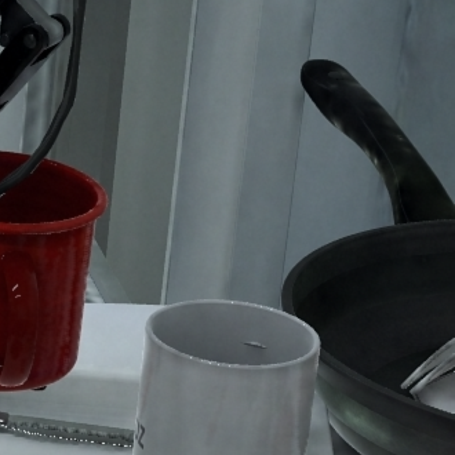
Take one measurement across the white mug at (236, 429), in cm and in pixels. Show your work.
Actual size ≈ 7.9 cm
Opposite edges: (136, 420), (308, 437)
Apparent size = √((308 - 136)² + (437 - 420)²) = 173 px
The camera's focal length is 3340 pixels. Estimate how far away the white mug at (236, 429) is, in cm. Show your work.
Distance from the camera = focal length · actual size / apparent size = 3340 · 7.9 / 173 = 152.5 cm
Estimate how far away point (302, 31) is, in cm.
230.6
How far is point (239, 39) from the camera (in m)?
2.346
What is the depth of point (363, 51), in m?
2.724
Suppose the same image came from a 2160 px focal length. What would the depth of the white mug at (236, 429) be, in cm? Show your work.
Distance from the camera = focal length · actual size / apparent size = 2160 · 7.9 / 173 = 98.6 cm
